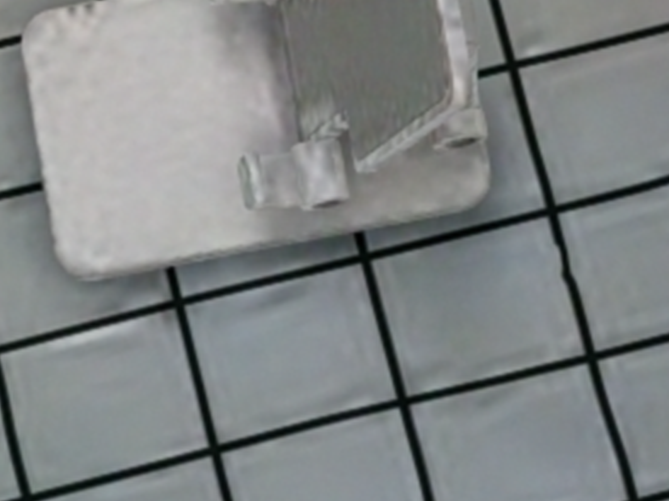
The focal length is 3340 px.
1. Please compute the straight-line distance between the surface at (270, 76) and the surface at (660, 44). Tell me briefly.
The distance separating the surface at (270, 76) and the surface at (660, 44) is roughly 0.098 m.
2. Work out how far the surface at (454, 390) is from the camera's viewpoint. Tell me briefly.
The estimated depth of the surface at (454, 390) from the camera is 0.816 m.
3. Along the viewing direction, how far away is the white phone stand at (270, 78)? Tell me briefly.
The white phone stand at (270, 78) is at a depth of 0.826 m.
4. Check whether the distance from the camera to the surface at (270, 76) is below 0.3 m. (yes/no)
no
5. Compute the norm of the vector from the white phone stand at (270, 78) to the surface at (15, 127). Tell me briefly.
From the white phone stand at (270, 78) to the surface at (15, 127) it is 0.065 m.
